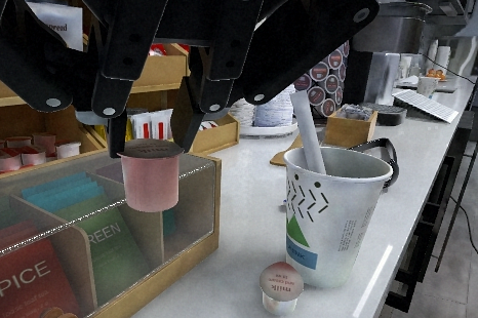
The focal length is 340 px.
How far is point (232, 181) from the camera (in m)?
0.54
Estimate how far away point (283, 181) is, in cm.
54.5
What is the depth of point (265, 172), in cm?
57.8
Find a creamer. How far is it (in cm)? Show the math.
Location: (149, 171)
Edge pixels: (123, 172), (178, 178)
Size in the image = √((178 − 123)² + (178 − 172)²) = 55 px
Physical size ≈ 2.7 cm
Depth = focal length × physical size ÷ size in the image = 340 × 2.7 ÷ 55 = 16.7 cm
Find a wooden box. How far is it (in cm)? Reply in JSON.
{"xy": [340, 129], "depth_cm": 74.8}
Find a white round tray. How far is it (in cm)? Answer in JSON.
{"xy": [275, 131], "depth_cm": 79.3}
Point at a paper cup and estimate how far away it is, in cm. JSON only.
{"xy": [323, 214], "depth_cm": 26.8}
